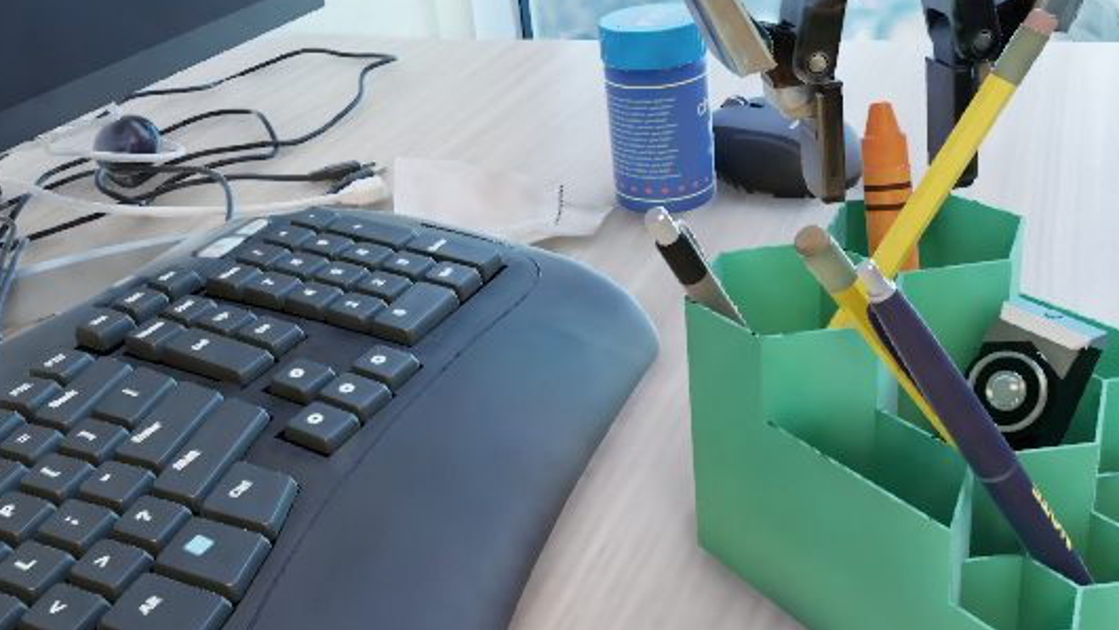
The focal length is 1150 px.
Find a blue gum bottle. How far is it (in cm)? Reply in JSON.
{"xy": [660, 106], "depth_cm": 55.8}
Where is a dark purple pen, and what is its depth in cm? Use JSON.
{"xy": [919, 361], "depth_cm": 25.0}
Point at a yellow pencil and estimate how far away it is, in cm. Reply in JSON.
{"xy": [1010, 68], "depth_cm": 29.1}
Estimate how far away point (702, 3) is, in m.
0.320
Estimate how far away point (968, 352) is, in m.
0.326
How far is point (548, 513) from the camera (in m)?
0.362
